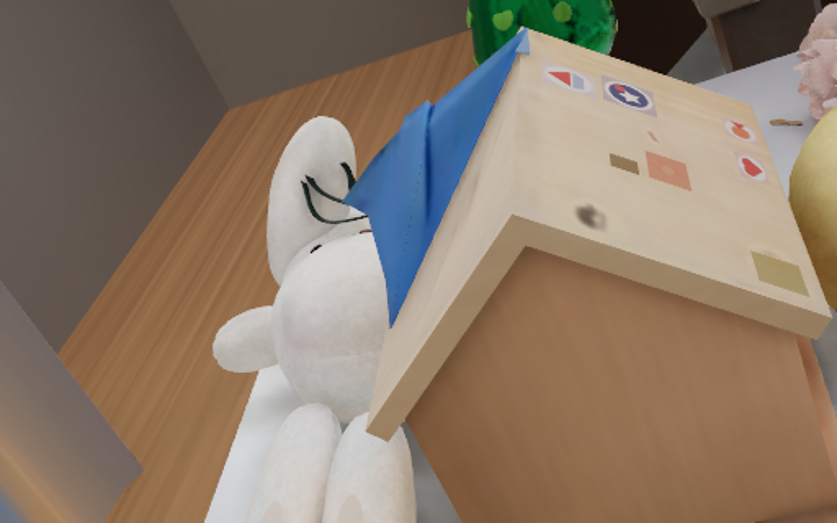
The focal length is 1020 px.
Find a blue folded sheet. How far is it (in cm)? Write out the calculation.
Location: (420, 170)
Opposite edges: (387, 142), (459, 178)
Apparent size = sqrt((459 - 387)^2 + (178 - 142)^2) = 80 px
Real size ≈ 4.9 cm
Distance = focal length * real size / apparent size = 1020 * 4.9 / 80 = 62.5 cm
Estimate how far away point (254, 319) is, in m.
0.84
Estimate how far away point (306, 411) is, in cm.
72.4
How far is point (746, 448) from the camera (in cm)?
54.5
